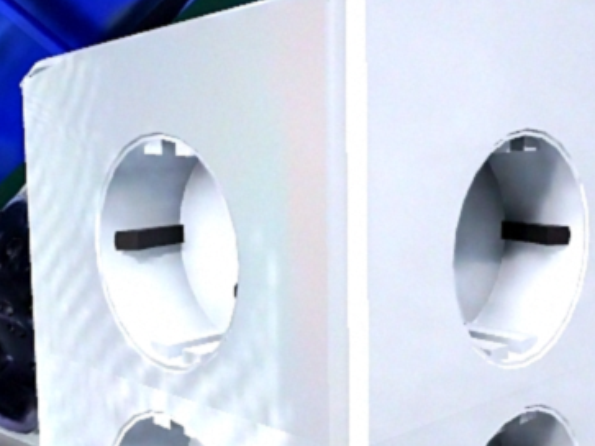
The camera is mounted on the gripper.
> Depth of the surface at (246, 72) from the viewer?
Roughly 14.7 cm.
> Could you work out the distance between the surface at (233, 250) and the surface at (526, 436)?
That's roughly 6.8 cm.
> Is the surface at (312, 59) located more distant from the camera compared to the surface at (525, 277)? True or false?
false
